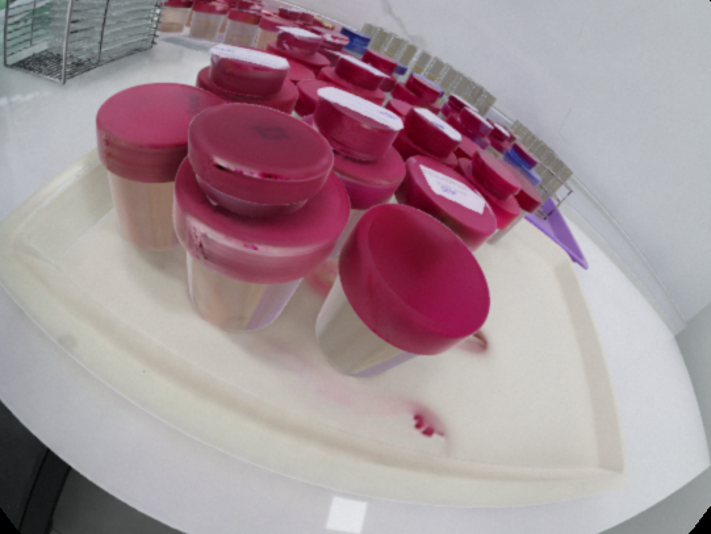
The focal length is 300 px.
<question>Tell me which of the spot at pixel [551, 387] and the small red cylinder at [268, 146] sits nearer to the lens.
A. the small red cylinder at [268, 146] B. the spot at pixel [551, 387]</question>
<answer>A. the small red cylinder at [268, 146]</answer>
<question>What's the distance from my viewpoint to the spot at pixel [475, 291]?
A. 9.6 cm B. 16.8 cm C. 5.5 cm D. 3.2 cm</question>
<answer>A. 9.6 cm</answer>
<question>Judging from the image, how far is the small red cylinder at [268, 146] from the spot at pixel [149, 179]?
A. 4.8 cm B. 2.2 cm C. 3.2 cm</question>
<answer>A. 4.8 cm</answer>
